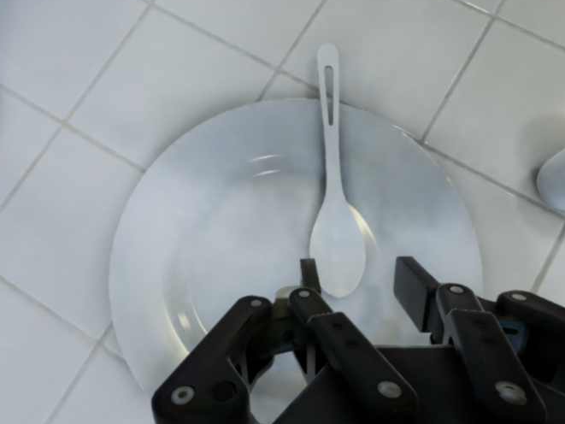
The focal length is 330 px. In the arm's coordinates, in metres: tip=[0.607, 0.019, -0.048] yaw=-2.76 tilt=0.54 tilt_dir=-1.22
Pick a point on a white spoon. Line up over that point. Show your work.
White spoon: at (342, 277)
Where the gripper would land: (343, 278)
Gap right in the image ≈ -0.001 m
Gap up in the image ≈ 0.001 m
Image right, in the arm's axes = (cos(yaw), sin(yaw)) = (cos(-2.76), sin(-2.76)) = (-0.928, -0.372)
Image up, in the arm's axes = (-sin(yaw), cos(yaw)) = (0.372, -0.928)
Move = gap right × image right + gap up × image up = -0.001 × (-0.928, -0.372) + 0.001 × (0.372, -0.928) = (0.001, -0.001) m
Goal = tip + move = (0.607, 0.019) + (0.001, -0.001) = (0.608, 0.018) m
Distance to move = √(0.001² + (-0.001)²) = 0.001 m
Lined up already (within 0.02 m)? 0.001 < 0.02, so yes
